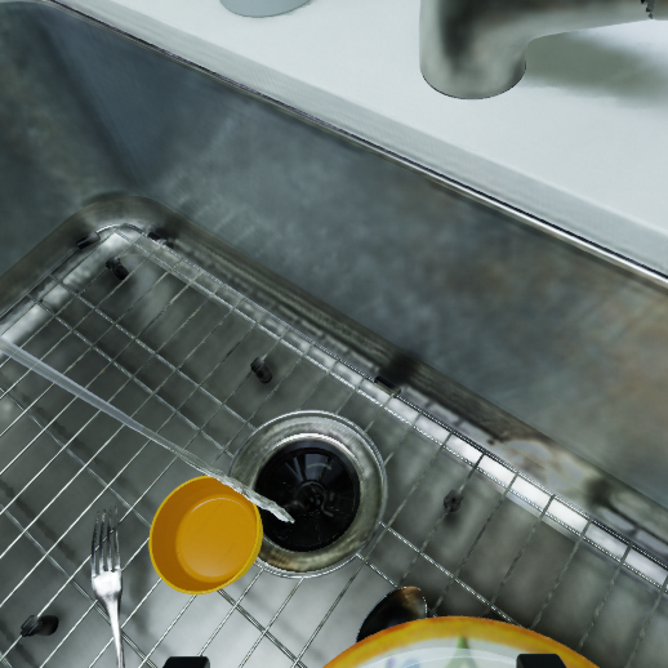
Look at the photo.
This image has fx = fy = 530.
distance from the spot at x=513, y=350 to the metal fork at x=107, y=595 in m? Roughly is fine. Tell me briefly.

Best guess: 0.31 m.

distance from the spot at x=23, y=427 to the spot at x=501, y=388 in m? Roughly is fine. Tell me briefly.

Best guess: 0.40 m.

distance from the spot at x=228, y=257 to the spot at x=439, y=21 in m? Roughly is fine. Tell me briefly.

Best guess: 0.31 m.

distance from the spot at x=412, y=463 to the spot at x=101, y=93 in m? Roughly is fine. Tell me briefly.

Best guess: 0.38 m.

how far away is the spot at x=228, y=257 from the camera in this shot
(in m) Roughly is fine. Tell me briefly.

I'd say 0.49 m.

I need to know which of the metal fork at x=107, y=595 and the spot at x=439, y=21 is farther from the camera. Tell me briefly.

The metal fork at x=107, y=595 sits farther back.

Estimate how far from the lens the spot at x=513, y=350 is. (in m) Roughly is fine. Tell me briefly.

About 0.31 m from the camera.

